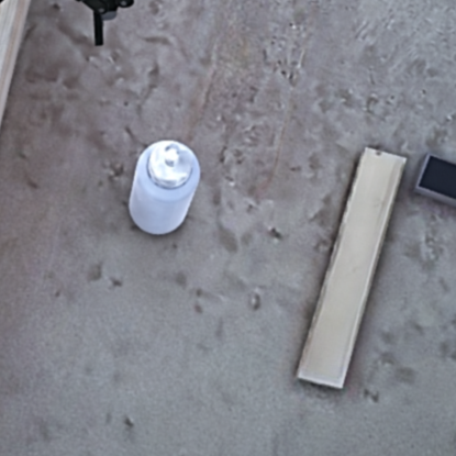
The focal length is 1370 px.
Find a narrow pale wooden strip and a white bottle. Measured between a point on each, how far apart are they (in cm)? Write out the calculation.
Narrow pale wooden strip: at (367, 196), depth ≈ 130.8 cm
White bottle: at (151, 218), depth ≈ 123.6 cm
Offset across the image ≈ 20.8 cm
Depth offset = 130.8 - 123.6 = 7.2 cm
Distance = √(offset across the image² + depth offset²) = √(20.8² + 7.2²) = 22.0 cm
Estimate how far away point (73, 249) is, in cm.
129.1
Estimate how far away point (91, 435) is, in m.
1.244
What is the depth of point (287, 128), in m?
1.337
